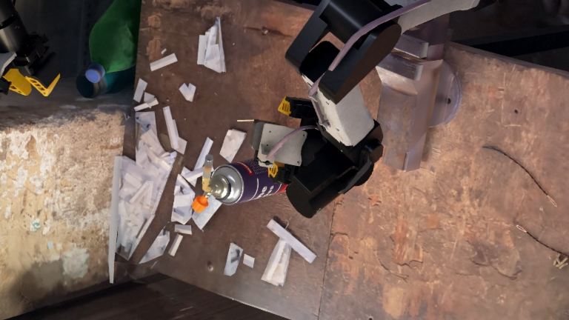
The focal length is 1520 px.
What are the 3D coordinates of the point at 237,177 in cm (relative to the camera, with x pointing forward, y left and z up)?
(233.3, 7.2, -2.7)

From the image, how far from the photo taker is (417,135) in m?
2.261

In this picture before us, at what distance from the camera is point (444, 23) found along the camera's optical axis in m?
2.231

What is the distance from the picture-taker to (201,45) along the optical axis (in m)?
2.523

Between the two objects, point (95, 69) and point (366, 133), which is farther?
point (95, 69)

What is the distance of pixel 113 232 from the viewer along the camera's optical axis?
2.700 m

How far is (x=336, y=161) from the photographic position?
2.131 m

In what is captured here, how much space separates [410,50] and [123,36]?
2.114ft

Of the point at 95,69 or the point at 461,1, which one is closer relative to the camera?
the point at 461,1

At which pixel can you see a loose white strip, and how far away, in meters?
(166, 110), 2.603 meters

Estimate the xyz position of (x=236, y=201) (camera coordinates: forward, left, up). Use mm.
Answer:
(2343, 74, -64)

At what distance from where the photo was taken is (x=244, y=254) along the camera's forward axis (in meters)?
2.546

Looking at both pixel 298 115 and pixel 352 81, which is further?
pixel 298 115

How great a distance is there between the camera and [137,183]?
2640 mm

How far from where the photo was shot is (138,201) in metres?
2.647

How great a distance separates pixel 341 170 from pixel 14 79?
584mm

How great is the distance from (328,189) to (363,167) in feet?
0.212

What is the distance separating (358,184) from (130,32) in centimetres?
63.5
